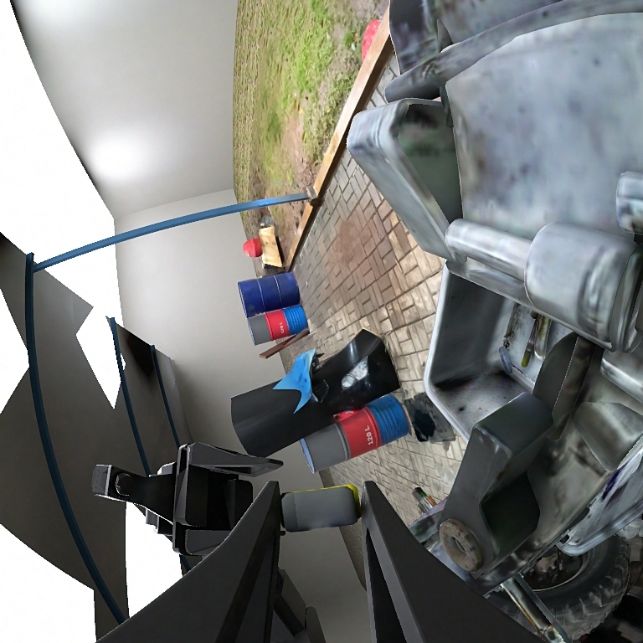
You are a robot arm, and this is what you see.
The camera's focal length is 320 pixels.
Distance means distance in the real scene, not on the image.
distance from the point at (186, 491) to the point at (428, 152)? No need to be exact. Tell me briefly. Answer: Roughly 0.27 m.
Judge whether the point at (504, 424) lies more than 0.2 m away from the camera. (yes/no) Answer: no
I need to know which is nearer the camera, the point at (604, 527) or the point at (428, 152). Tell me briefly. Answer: It looks like the point at (428, 152) is nearer.
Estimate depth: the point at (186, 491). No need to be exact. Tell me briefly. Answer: Maybe 0.22 m.
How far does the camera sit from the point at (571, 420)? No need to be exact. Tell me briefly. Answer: About 0.07 m from the camera.
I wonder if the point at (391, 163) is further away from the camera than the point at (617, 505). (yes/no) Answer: no
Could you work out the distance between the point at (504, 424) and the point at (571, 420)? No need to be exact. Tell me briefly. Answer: approx 0.02 m
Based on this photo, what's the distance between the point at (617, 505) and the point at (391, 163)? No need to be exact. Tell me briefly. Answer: My estimate is 0.33 m.
